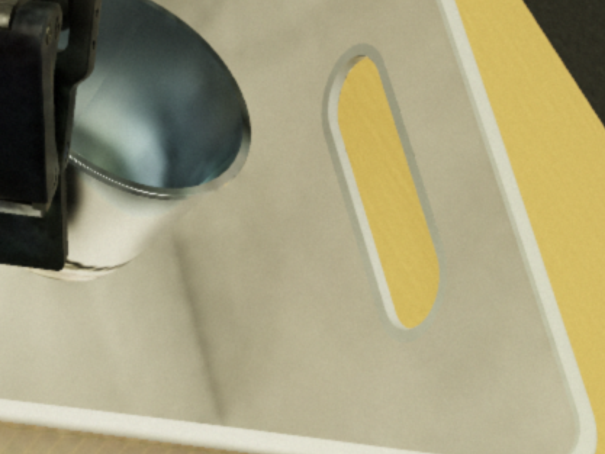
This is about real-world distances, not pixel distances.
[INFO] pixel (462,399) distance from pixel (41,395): 0.15m.
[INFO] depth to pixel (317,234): 1.08m.
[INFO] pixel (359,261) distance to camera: 1.05m.
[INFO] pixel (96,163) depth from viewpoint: 1.00m.
